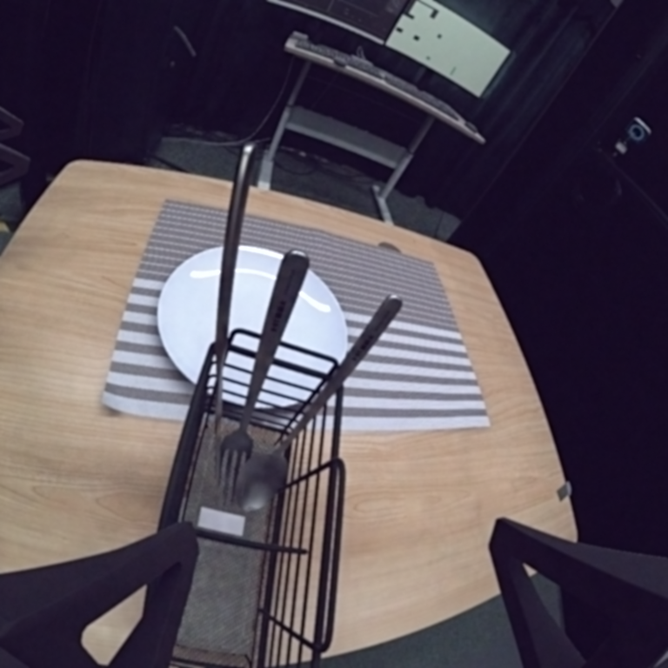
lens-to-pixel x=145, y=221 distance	14.6 in.
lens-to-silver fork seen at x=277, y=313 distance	6.3 in.
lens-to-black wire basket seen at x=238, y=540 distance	5.6 in.
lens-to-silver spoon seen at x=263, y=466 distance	9.2 in.
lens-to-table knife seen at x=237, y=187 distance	5.5 in.
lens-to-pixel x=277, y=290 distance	6.1 in.
